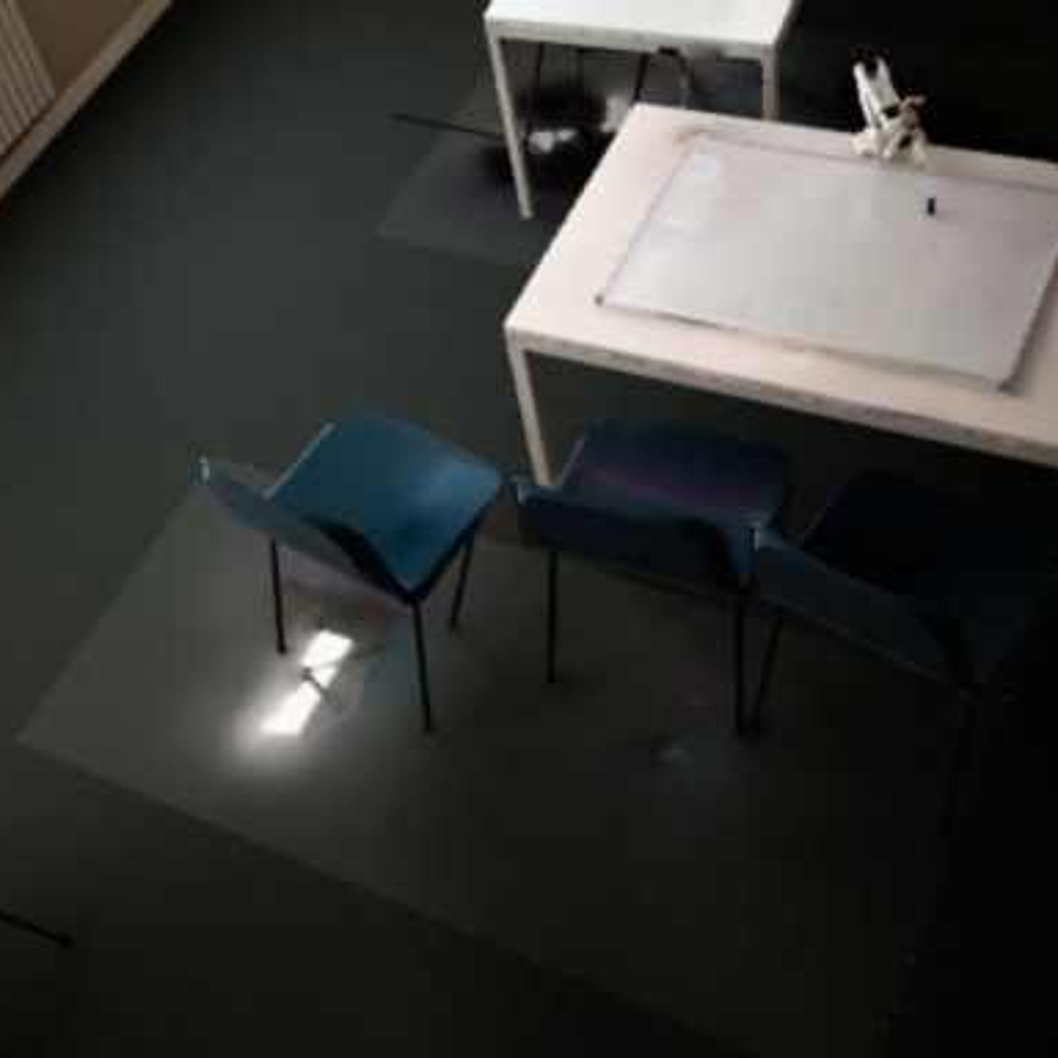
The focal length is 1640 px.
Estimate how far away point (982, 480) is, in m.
4.065
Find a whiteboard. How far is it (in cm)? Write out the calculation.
Location: (984, 252)
Edges: (647, 207), (1046, 293)
Size in the image = sqrt((1046 - 647)**2 + (293 - 207)**2) = 408 px
True size ~ 89.7 cm
Depth = focal length * true size / size in the image = 1640 * 89.7 / 408 = 360.6 cm
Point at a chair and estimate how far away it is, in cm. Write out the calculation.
Location: (863, 560)
Edges: (752, 550), (996, 686)
Size in the image = sqrt((996 - 752)**2 + (686 - 550)**2) = 279 px
True size ~ 55.0 cm
Depth = focal length * true size / size in the image = 1640 * 55.0 / 279 = 323.3 cm
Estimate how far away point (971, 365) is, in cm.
334.4
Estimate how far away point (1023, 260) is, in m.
3.485
